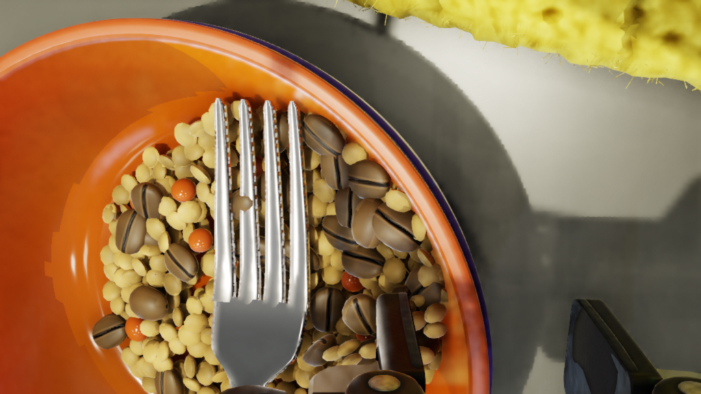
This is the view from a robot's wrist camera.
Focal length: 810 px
Prompt: The spot at pixel (468, 323): less than 11 cm from camera?
Response: no

Prompt: Give me the depth of the silver utensil at (255, 344). Use cm.
Response: 19.5

Prompt: distance from camera to the spot at pixel (236, 54)? Use cm.
Response: 15.4

Prompt: Tell me the distance from the viewpoint to the spot at pixel (246, 247). Use cm.
Response: 19.6

Prompt: Tell me the distance from the viewpoint to the spot at pixel (249, 174). Use cm.
Response: 19.2

Prompt: How far into the scene is the spot at pixel (577, 305), counting from the camera? Use cm.
Response: 16.7

